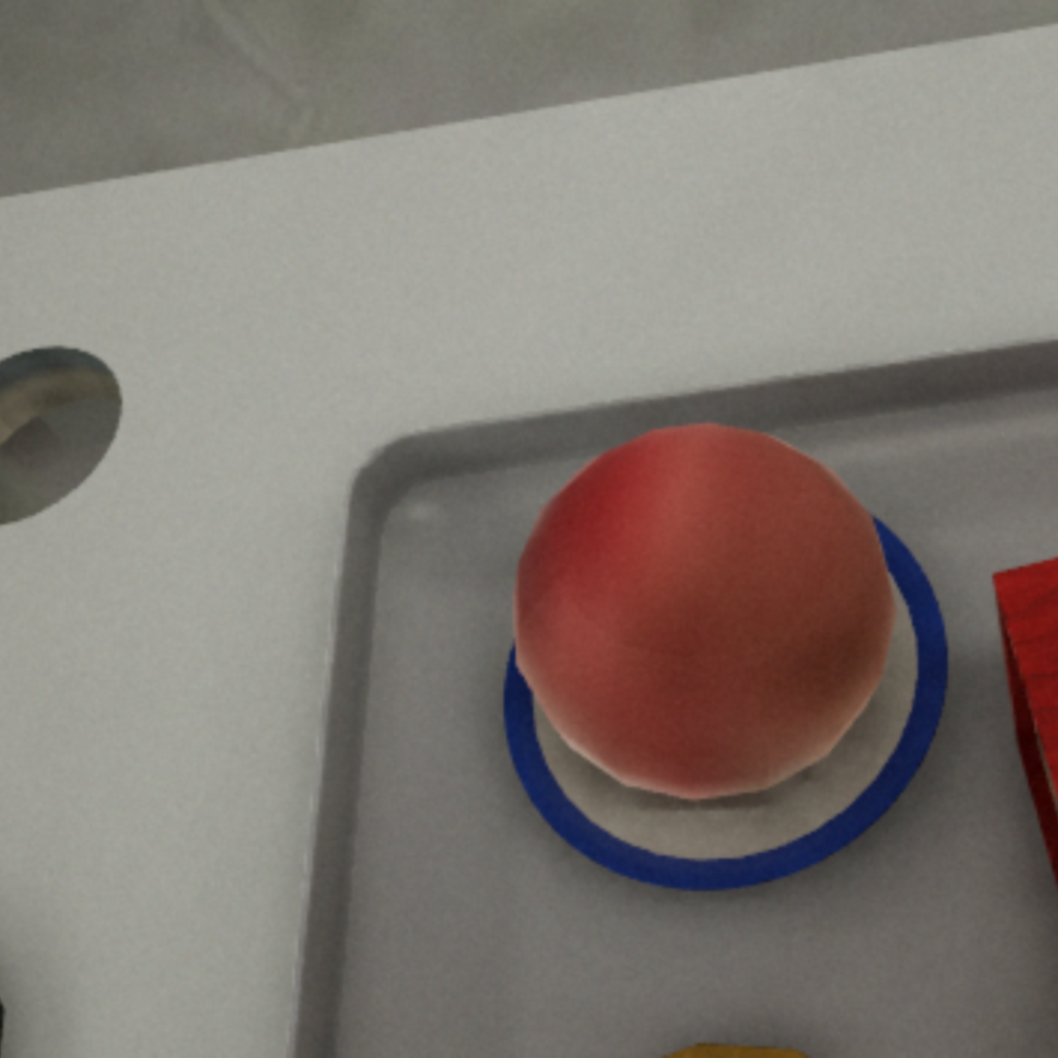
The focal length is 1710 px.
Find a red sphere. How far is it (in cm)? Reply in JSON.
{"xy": [675, 657], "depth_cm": 31.7}
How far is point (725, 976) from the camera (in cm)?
35.0
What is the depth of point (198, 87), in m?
1.717
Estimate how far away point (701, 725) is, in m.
0.320
